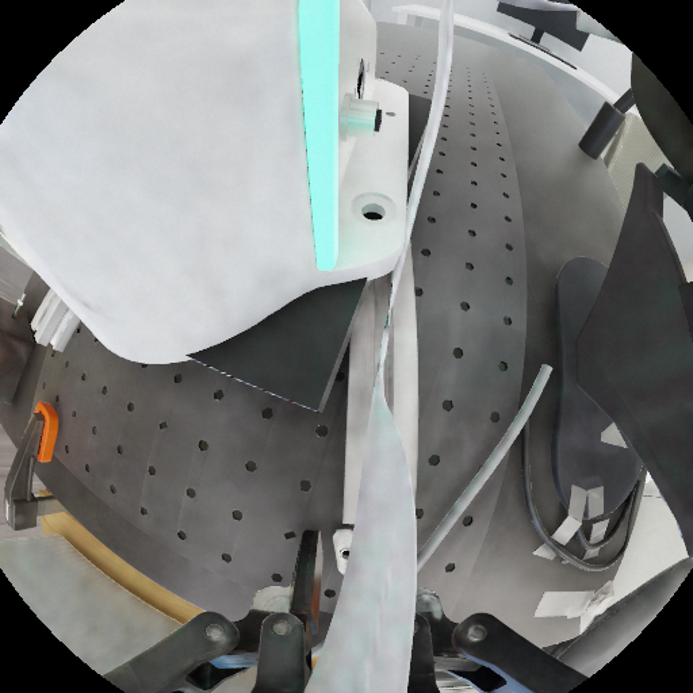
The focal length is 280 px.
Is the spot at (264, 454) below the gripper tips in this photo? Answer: no
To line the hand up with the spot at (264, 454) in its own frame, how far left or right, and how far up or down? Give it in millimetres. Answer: left by 35 mm, then up by 27 mm
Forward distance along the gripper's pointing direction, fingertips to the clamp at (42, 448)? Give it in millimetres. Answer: 6 mm
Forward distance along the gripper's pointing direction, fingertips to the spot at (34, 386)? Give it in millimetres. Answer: 46 mm
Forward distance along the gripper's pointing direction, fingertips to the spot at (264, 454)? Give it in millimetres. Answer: 27 mm
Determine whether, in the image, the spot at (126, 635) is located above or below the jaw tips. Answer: below
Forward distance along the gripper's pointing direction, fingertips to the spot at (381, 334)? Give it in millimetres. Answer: 35 mm
